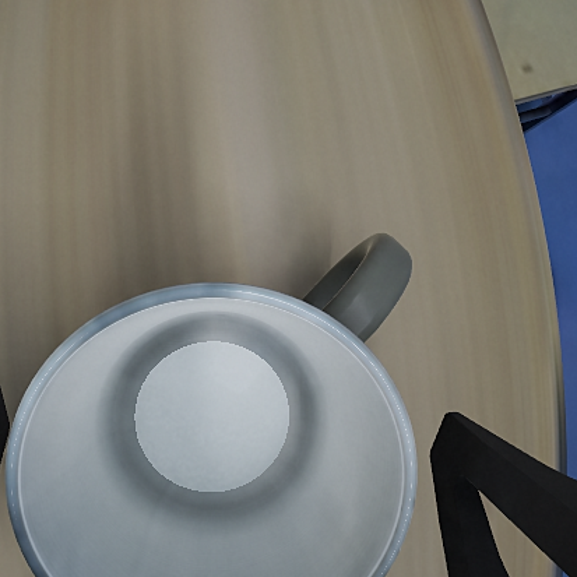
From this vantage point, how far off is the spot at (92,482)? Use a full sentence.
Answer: From the viewpoint of this photo, the spot at (92,482) is 13.1 cm away.
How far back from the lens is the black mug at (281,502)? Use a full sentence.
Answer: Measured from the camera, the black mug at (281,502) is 16.1 cm away.
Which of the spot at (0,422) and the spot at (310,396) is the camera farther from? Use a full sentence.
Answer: Between the spot at (0,422) and the spot at (310,396), the object deeper in the scene is the spot at (310,396).
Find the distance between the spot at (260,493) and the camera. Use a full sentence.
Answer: The camera is separated from the spot at (260,493) by 16.9 cm.
